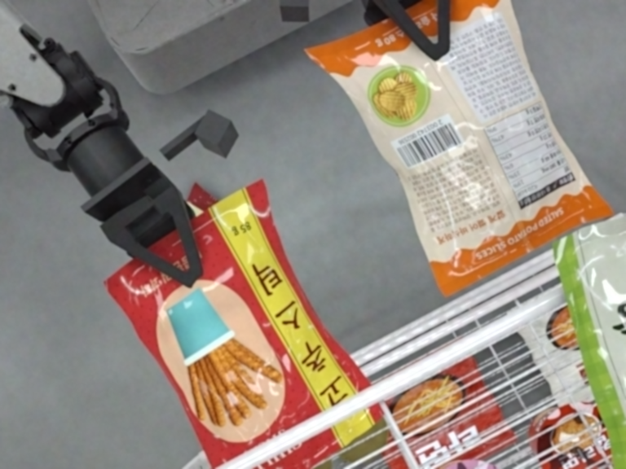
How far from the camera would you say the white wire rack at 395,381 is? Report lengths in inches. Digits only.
19.2
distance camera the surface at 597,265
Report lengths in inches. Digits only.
18.5
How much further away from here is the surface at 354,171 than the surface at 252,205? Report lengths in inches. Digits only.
28.8
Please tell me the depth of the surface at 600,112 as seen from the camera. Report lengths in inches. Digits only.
54.7
